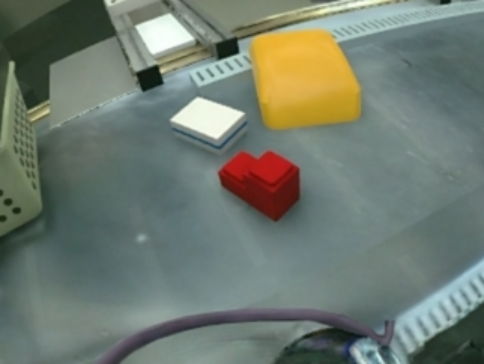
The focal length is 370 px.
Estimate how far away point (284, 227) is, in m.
0.29
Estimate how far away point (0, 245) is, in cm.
32.7
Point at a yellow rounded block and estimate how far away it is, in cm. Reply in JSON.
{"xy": [307, 94], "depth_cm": 34.7}
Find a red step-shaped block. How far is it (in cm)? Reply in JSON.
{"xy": [272, 188], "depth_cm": 26.5}
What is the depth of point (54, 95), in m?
0.48
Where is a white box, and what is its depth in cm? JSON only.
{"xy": [212, 136], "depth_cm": 33.3}
